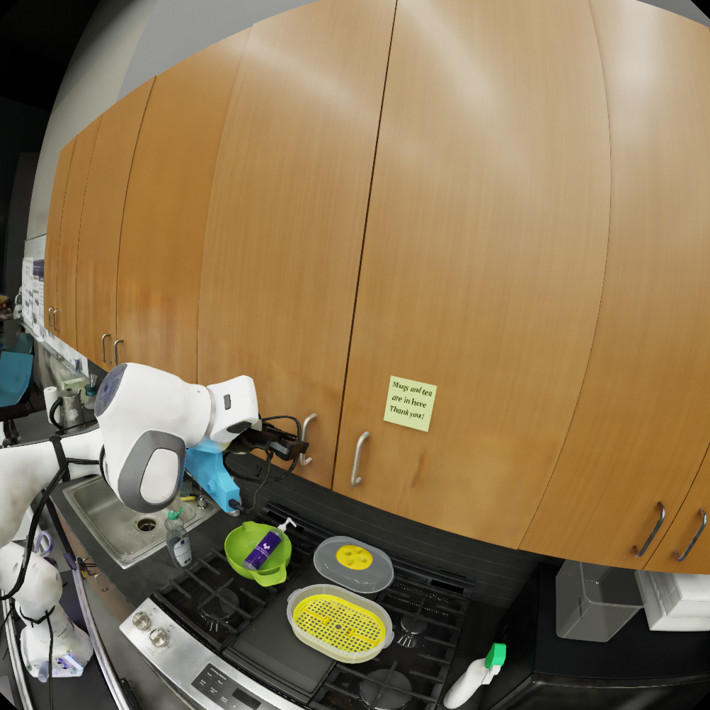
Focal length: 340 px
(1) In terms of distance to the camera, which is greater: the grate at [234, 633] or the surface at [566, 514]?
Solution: the grate at [234, 633]
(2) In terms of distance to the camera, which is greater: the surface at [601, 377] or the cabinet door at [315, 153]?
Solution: the cabinet door at [315, 153]
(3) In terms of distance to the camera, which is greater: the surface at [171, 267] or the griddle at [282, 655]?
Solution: the surface at [171, 267]
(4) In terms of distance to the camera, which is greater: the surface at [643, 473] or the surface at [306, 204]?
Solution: the surface at [306, 204]
